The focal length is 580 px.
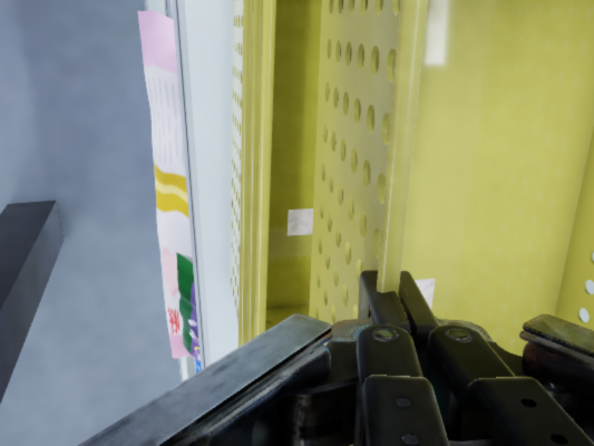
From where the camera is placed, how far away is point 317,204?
0.249m

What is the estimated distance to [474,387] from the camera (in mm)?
100

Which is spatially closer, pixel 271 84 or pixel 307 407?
pixel 307 407

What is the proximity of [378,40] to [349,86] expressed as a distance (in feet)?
0.108

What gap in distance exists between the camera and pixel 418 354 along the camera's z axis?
5.20 inches

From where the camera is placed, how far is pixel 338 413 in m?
0.116

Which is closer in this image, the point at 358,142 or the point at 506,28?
the point at 358,142

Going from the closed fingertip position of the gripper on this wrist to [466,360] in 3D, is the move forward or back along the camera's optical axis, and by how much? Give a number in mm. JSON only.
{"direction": "back", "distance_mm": 56}

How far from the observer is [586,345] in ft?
0.368

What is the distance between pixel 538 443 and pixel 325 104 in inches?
6.42

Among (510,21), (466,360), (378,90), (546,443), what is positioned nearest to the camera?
(546,443)

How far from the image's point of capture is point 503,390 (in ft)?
0.317

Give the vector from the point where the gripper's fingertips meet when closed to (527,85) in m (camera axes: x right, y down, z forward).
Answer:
(0.080, -0.085, 0.094)

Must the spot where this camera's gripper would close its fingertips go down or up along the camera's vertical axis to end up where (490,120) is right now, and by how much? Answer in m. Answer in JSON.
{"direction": "up", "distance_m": 0.070}

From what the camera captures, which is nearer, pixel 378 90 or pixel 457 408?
pixel 457 408

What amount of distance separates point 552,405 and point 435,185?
0.184m

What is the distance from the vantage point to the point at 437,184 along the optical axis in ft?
0.884

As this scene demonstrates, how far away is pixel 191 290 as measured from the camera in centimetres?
65.9

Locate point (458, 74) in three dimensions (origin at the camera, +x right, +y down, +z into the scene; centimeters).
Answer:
(7.1, -6.5, 25.3)

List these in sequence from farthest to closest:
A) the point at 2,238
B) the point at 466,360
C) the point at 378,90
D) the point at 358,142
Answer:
the point at 2,238 > the point at 358,142 > the point at 378,90 > the point at 466,360

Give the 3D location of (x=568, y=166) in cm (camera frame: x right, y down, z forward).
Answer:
(13.3, -2.8, 28.3)

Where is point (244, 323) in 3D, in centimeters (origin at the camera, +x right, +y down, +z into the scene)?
(-3.2, 6.2, 35.7)

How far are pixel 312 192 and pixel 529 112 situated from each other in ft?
0.587

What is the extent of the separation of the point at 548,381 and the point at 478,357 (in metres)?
0.015

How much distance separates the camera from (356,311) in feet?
0.631

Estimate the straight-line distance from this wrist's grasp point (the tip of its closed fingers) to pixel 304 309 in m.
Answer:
0.276

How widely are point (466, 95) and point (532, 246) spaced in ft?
0.297
